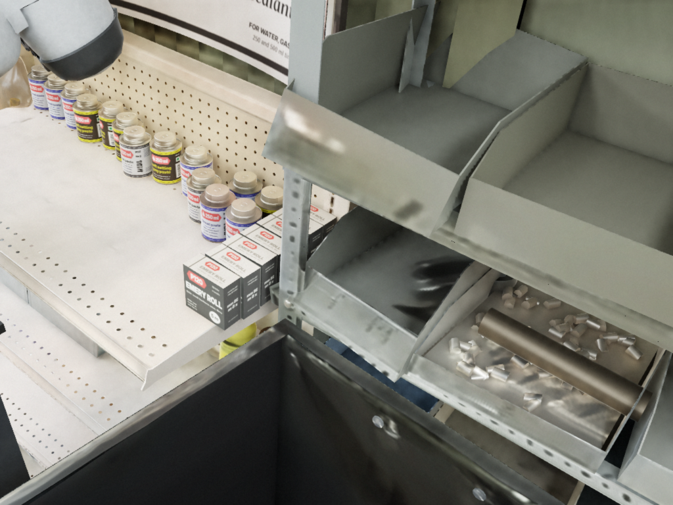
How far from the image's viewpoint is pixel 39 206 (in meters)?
1.214

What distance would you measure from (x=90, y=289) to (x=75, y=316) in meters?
0.055

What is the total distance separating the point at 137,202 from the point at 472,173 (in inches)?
30.97

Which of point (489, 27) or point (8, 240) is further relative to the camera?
point (8, 240)

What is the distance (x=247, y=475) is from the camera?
1.083 metres

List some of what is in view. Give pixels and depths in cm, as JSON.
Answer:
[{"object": "can", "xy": [134, 158], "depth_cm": 129.3}, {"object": "emery roll box", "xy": [202, 283], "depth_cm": 96.7}]

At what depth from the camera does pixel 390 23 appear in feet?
2.978

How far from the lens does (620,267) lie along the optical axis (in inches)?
24.77

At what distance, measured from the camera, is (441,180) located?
2.249 feet

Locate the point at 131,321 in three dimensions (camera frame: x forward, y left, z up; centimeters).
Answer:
(135.5, 44.3, -14.9)

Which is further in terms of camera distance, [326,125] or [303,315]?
[303,315]

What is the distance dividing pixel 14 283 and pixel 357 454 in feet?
3.104

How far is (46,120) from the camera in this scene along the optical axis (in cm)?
149.6

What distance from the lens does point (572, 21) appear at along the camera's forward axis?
95.4cm

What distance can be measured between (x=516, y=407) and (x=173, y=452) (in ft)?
1.546

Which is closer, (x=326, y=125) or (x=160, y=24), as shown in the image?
(x=326, y=125)

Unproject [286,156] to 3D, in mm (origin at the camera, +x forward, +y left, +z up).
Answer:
(800, 63, 123)

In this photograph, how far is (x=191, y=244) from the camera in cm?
116.1
